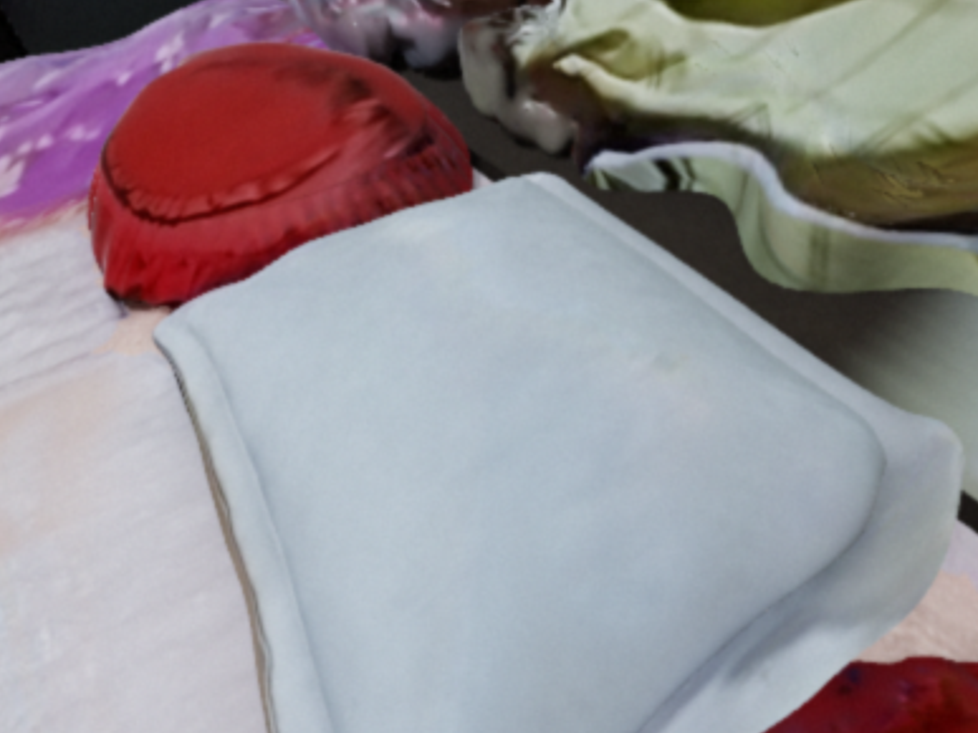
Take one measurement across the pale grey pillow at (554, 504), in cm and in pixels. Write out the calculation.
Actual size: about 37.6 cm
Opposite edges: (243, 590), (899, 409)
Size in pixels = sqrt((899 - 243)^2 + (590 - 409)^2) = 681 px
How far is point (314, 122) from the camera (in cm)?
48.6
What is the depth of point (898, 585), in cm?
26.8
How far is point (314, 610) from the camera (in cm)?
23.9
